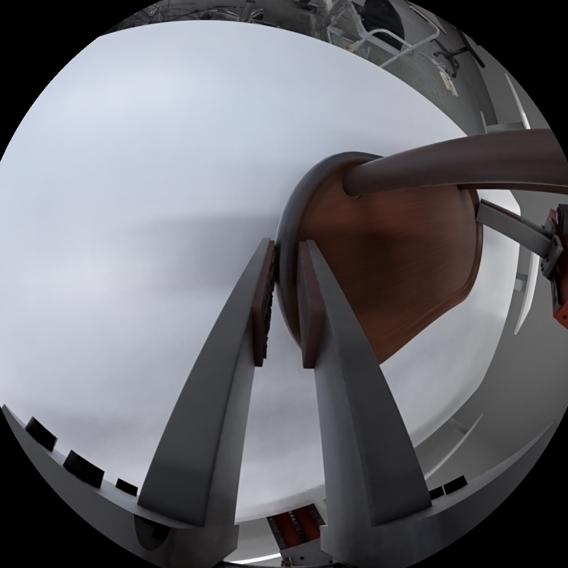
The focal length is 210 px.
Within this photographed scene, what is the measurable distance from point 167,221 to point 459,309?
16.40 inches

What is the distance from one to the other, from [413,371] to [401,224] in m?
0.251

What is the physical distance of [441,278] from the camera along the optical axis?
0.145 metres

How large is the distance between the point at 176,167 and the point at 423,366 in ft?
1.272

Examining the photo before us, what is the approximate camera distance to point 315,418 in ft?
0.680

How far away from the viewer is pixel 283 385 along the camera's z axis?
178mm

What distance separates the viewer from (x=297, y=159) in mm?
136

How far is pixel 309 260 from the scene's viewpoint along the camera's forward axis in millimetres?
71

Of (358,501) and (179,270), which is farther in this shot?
(179,270)

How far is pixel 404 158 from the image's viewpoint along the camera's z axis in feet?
0.191

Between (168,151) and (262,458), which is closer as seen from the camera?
(168,151)

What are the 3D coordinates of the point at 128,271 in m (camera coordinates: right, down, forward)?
(-0.103, -0.008, 0.115)

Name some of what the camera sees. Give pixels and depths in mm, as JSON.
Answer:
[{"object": "brown wooden dowel", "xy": [456, 153], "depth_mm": 39}]

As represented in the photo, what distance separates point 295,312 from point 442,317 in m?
0.282

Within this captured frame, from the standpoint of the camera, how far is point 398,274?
12.3 centimetres

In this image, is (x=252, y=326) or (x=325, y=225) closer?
(x=252, y=326)

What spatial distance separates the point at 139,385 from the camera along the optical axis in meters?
0.133

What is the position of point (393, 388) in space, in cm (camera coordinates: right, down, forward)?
(15.6, 14.9, 25.0)
